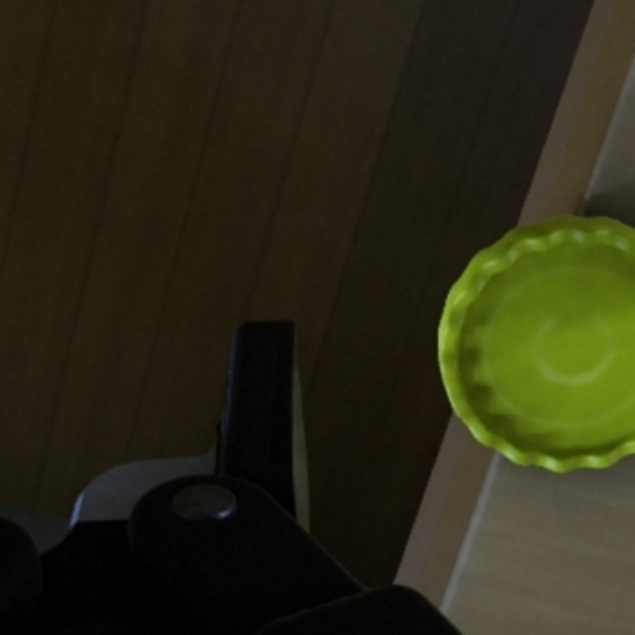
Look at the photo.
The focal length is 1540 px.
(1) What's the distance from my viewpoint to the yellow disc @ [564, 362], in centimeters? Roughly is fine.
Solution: 19
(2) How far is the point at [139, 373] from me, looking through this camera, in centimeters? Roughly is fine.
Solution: 102
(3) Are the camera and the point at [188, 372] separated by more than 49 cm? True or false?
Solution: true
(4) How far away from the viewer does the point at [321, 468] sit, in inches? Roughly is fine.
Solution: 41
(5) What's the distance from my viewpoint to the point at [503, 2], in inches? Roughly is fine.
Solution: 36
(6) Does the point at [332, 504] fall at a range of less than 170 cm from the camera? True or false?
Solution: true
